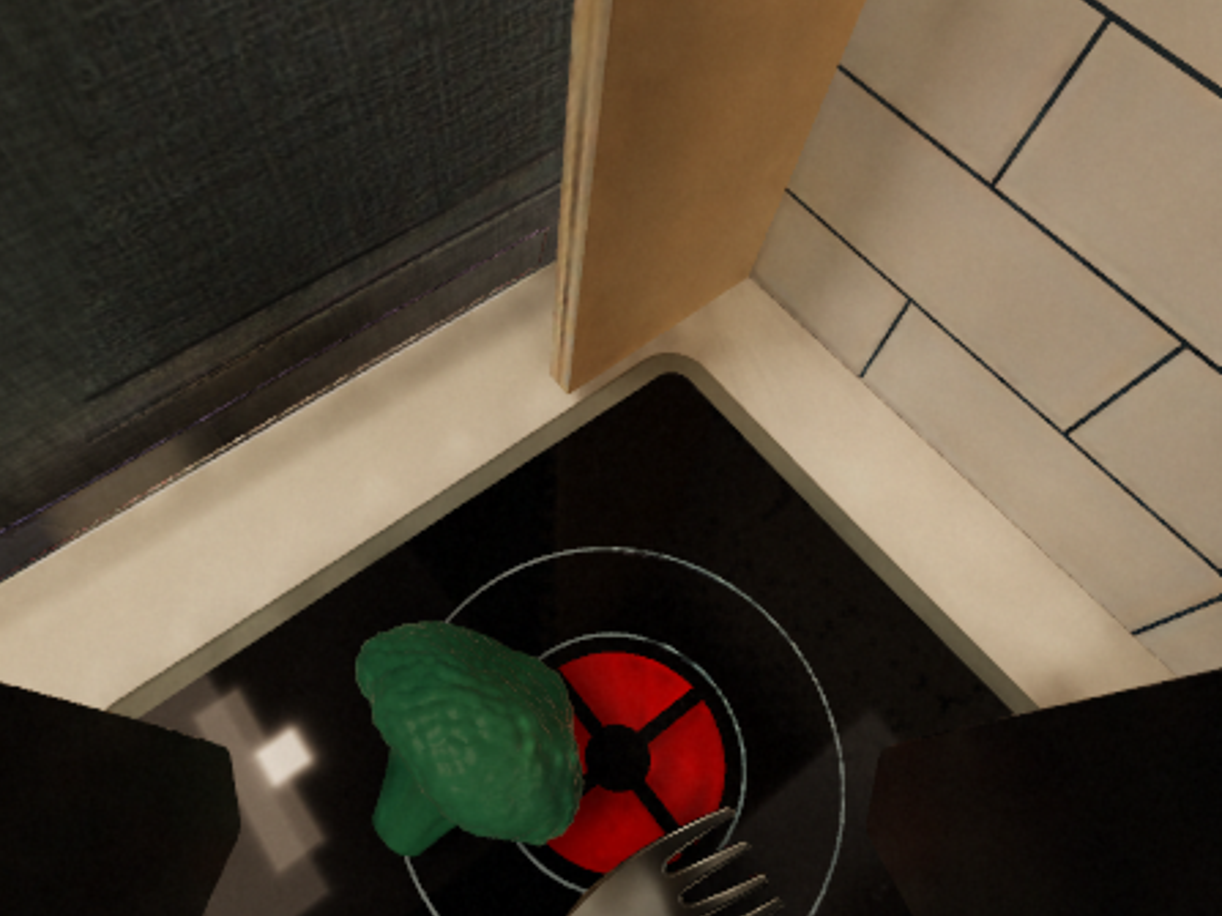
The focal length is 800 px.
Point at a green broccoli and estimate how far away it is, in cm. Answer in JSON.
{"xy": [477, 709], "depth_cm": 15.2}
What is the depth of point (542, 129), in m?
0.33
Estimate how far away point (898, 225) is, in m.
0.20
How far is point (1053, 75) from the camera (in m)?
0.15
